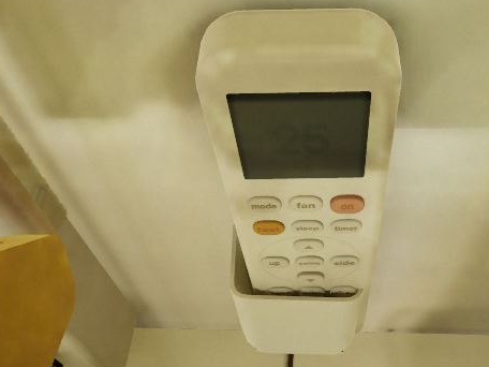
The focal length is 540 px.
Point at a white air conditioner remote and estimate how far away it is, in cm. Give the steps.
Location: (316, 176)
Endpoints: (213, 149), (387, 175)
Apparent size = sqrt((387 - 213)^2 + (175 - 149)^2) = 176 px
Actual size: about 4.7 cm
Depth = focal length * actual size / apparent size = 540 * 4.7 / 176 = 14.4 cm
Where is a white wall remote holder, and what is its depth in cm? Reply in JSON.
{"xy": [322, 314], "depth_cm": 21.5}
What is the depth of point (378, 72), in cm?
11.6
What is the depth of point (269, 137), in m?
0.133
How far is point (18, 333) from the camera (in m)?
0.079
